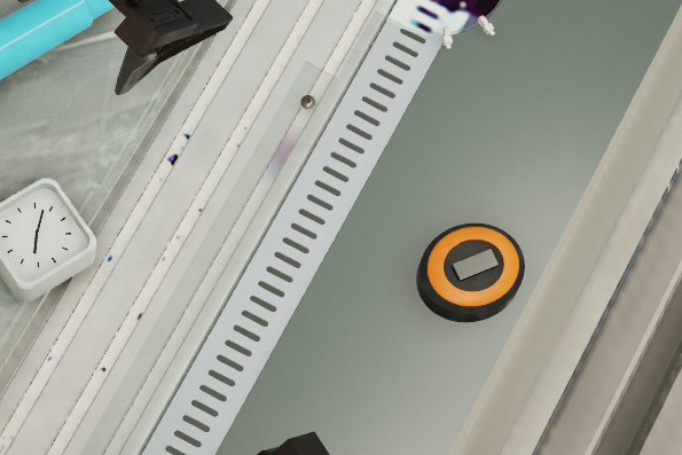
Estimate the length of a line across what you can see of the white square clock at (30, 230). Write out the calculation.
Real size ≈ 6.1 cm
Endpoints: (10, 197), (62, 281)
Size in the image = √((62 − 10)² + (281 − 197)²) = 99 px
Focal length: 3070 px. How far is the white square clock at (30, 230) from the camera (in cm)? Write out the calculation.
Depth = focal length × real size ÷ size in the image = 3070 × 6.1 ÷ 99 = 189.2 cm
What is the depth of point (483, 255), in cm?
191.1
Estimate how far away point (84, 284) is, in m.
1.899
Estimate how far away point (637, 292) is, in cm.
68.6
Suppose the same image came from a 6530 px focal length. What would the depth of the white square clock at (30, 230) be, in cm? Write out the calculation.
Depth = focal length × real size ÷ size in the image = 6530 × 6.1 ÷ 99 = 402.4 cm
